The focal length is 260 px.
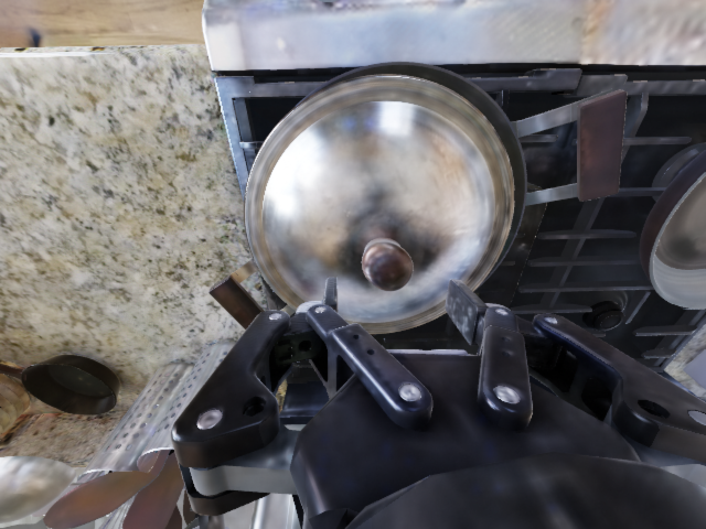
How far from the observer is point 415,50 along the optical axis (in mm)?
258

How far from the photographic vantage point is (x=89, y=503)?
30.6 centimetres

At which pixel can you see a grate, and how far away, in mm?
[563, 261], 368 mm

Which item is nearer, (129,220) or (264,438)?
(264,438)

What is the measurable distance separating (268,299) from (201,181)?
7.37 inches

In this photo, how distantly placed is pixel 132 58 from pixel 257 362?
14.60 inches

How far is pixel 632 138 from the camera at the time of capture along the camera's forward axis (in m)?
0.289

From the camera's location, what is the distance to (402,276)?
201 millimetres

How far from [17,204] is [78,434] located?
0.496m

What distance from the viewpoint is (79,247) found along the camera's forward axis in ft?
1.251

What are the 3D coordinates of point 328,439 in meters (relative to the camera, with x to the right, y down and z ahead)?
(-0.006, 0.042, 0.062)

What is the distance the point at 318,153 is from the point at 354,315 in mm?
173

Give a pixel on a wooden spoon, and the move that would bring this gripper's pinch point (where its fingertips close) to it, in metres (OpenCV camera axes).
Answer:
(116, 488), offset (-0.319, 0.264, 0.156)

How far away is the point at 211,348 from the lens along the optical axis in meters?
0.469

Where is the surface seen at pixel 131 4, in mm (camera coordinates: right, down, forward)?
(-783, -919, 920)

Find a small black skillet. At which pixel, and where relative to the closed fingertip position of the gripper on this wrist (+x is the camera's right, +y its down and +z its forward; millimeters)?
(62, 382), offset (-616, 226, 361)

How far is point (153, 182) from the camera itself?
33.6 cm

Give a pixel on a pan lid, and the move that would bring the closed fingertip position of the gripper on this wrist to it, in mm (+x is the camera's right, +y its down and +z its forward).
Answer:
(377, 191), offset (-5, -74, 42)

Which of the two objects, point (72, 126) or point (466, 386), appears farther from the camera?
point (72, 126)

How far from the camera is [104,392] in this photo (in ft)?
1.795
